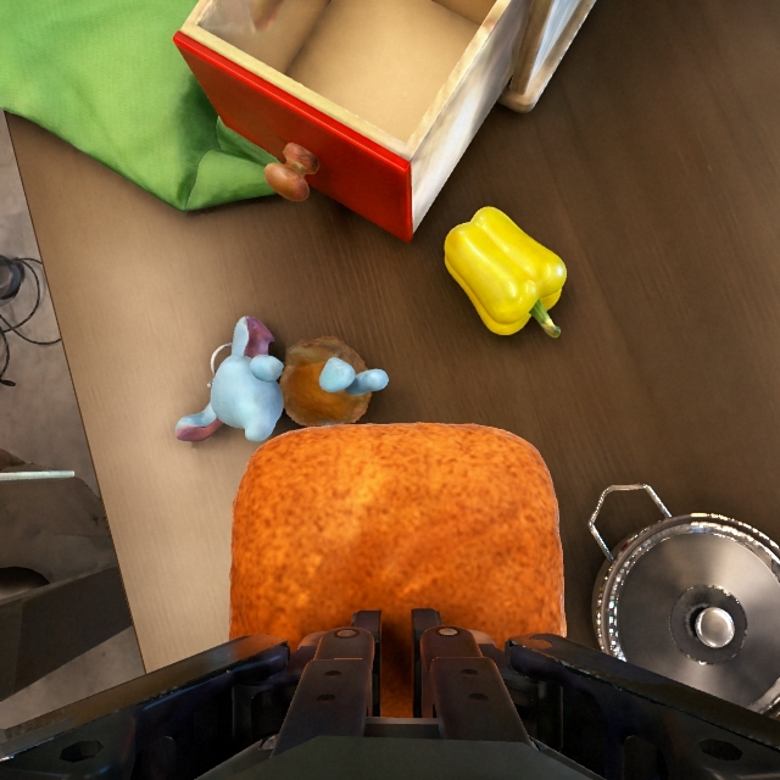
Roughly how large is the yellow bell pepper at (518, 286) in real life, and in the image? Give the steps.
Physical span: about 7.2 cm
Edge pixels: (471, 220), (555, 337)
Span in the image = sqrt((555 - 471)^2 + (337 - 220)^2) = 144 px
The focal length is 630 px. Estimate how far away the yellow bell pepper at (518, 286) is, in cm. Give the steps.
Depth = focal length * physical span / span in the image = 630 * 7.2 / 144 = 31.5 cm
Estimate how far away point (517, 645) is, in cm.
13.2
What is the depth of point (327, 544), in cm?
16.8
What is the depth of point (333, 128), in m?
0.257
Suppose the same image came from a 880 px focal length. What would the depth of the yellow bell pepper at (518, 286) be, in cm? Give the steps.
Depth = focal length * physical span / span in the image = 880 * 7.2 / 144 = 44.0 cm
